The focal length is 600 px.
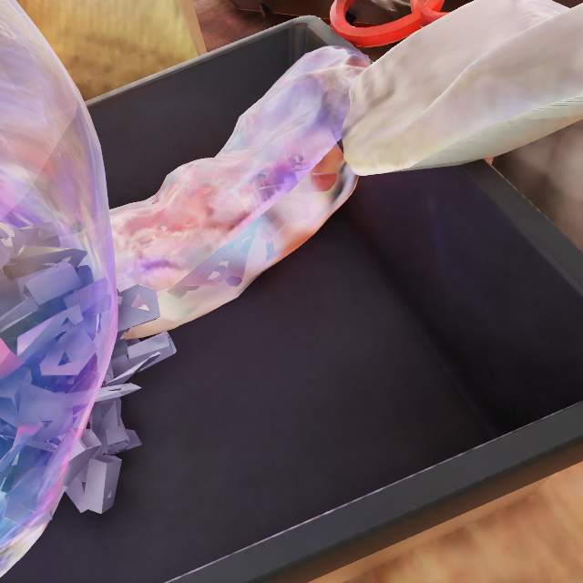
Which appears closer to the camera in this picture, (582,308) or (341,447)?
(582,308)

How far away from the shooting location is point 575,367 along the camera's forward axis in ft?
0.440

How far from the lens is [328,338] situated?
0.216m

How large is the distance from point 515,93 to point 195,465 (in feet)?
0.468

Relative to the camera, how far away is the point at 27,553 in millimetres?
187

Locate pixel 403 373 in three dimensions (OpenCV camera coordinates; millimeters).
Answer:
(37, 27, 198)

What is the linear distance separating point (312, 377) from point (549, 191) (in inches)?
3.73

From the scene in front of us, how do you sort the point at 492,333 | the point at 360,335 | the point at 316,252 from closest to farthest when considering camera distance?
the point at 492,333
the point at 360,335
the point at 316,252

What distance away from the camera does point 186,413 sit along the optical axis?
20.9 cm

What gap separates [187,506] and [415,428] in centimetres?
7.4

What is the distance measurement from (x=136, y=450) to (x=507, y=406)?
0.121 meters

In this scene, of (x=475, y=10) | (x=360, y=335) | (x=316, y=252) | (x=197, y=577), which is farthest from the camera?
(x=316, y=252)

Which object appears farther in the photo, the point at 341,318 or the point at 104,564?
the point at 341,318

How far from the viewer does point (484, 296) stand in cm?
16.6

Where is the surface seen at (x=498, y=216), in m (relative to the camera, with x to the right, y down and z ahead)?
(0.053, -0.019, 0.152)

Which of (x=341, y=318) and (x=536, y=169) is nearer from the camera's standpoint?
(x=536, y=169)

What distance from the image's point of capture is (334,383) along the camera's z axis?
0.662 feet

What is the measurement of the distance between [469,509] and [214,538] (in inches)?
3.55

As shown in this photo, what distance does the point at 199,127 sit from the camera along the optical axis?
29.4cm

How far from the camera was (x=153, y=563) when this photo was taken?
0.174 m

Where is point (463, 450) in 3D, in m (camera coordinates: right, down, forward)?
(0.050, 0.046, 0.174)

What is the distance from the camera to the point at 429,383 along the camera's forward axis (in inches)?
7.58

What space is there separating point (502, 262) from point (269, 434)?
9.1 centimetres
